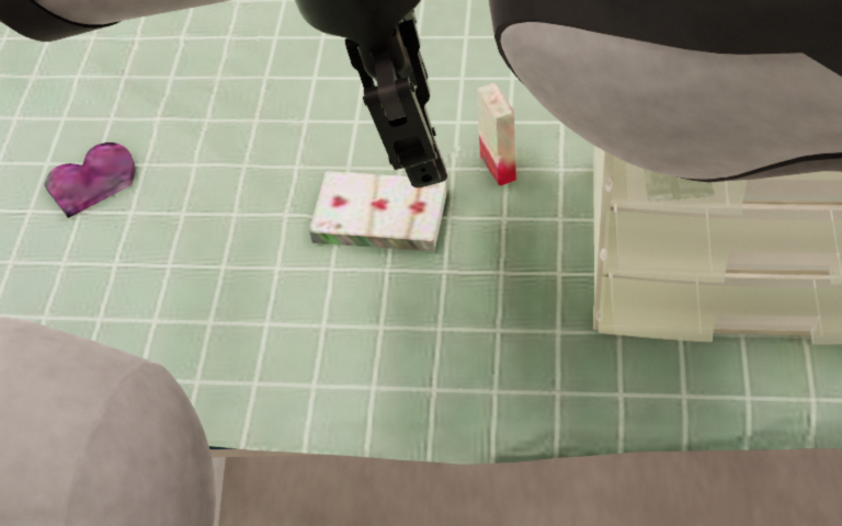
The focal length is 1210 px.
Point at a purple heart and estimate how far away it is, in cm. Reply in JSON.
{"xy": [112, 160], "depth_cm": 90.6}
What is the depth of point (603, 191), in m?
0.681
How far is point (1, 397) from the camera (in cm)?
32.3
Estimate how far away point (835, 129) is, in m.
0.236
